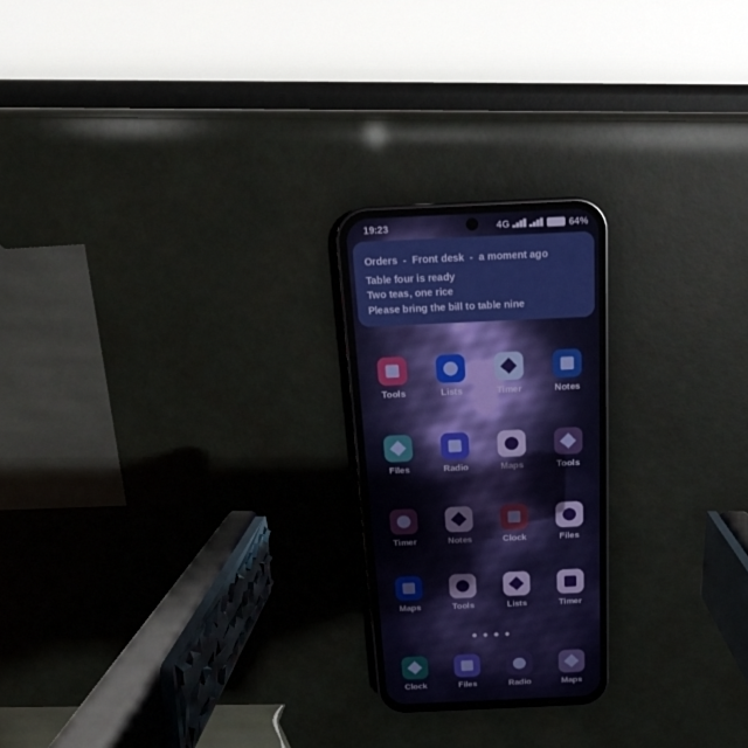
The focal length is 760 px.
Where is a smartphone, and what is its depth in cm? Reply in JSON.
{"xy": [505, 343], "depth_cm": 21.9}
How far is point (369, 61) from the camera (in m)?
0.246
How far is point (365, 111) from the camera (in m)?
0.214
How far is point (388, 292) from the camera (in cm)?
21.5
